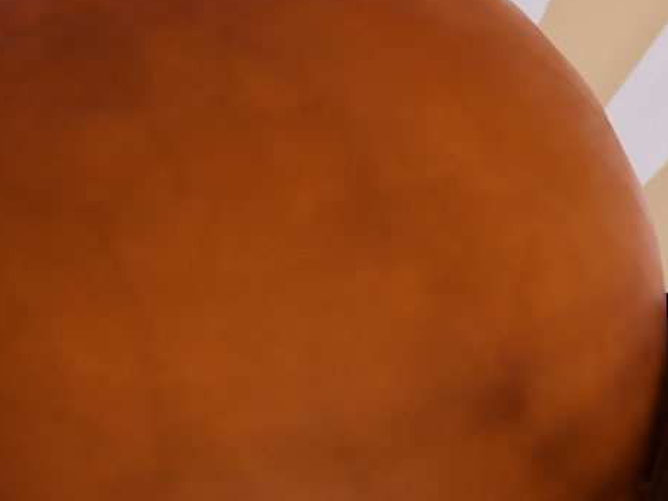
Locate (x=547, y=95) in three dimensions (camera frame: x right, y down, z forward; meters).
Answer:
(0.013, -0.009, 0.087)

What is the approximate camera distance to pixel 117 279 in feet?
0.239

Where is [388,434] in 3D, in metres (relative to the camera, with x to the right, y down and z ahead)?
(0.003, 0.010, 0.074)

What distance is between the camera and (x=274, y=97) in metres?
0.077

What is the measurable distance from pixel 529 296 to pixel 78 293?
24 millimetres

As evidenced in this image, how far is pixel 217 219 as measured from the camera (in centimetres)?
7.4

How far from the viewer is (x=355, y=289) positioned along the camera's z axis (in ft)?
0.243

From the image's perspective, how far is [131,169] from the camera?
2.94 inches

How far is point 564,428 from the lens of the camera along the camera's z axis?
0.264 feet

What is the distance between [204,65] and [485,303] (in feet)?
0.065

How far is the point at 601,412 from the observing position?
8.3 centimetres

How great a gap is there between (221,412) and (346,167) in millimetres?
14

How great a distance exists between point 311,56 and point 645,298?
2.6 cm

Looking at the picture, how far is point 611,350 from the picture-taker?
0.274 feet
